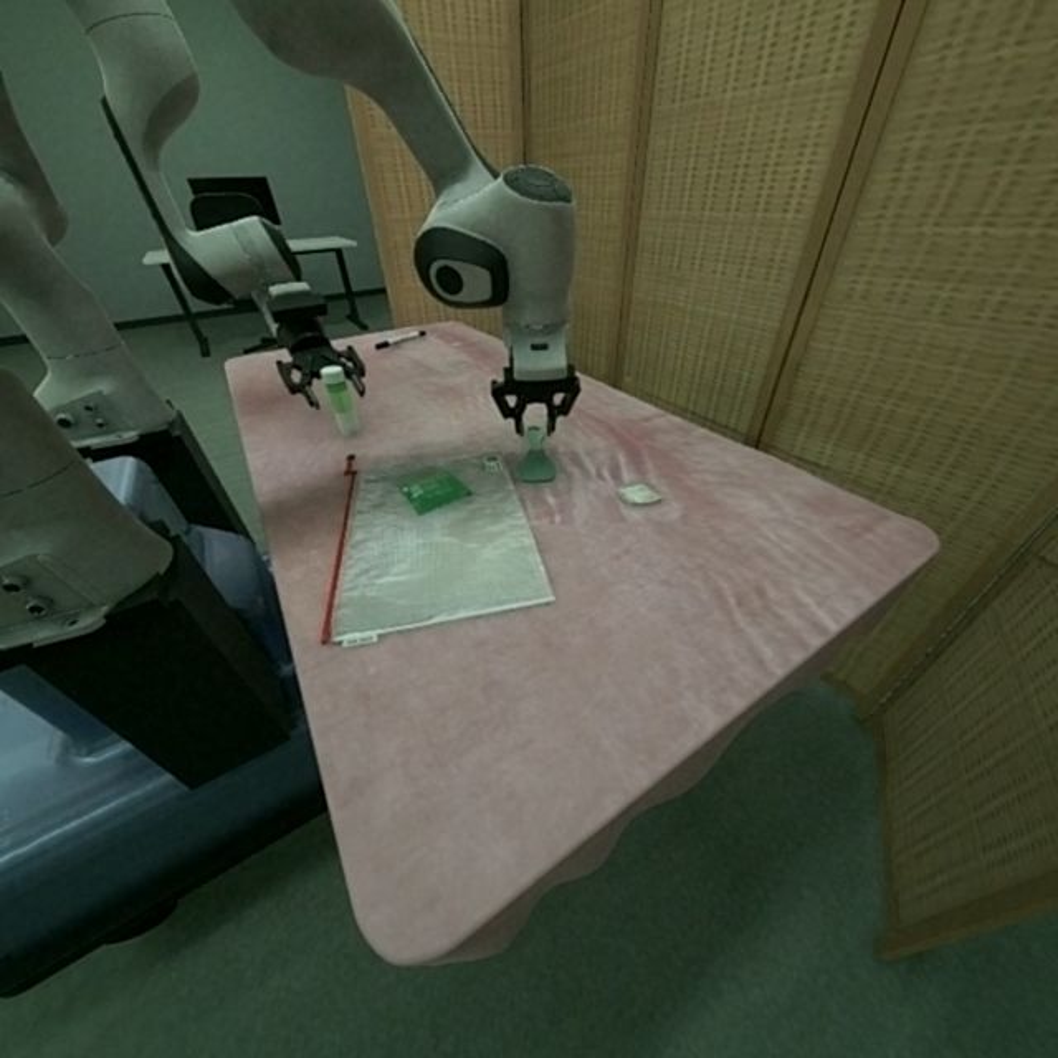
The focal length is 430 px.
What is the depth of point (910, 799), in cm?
84.1
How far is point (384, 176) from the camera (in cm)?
120.3
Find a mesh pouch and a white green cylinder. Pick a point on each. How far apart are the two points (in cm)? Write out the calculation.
Mesh pouch: pixel (447, 544), depth ~ 53.6 cm
White green cylinder: pixel (341, 409), depth ~ 75.4 cm
Gap across the image ~ 32.3 cm
Depth gap = 75.4 - 53.6 = 21.8 cm
Distance = sqrt(gap across the image**2 + depth gap**2) = sqrt(32.3**2 + 21.8**2) = 39.0 cm
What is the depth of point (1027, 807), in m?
0.586
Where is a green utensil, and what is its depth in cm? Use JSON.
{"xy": [538, 471], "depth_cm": 66.4}
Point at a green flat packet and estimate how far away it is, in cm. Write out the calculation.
Position in the image: (417, 491)
Edges: (408, 500), (459, 479)
Apparent size = sqrt((459 - 408)**2 + (500 - 479)**2) = 55 px
Real size ~ 8.5 cm
Distance from the camera = focal length * real size / apparent size = 430 * 8.5 / 55 = 66.5 cm
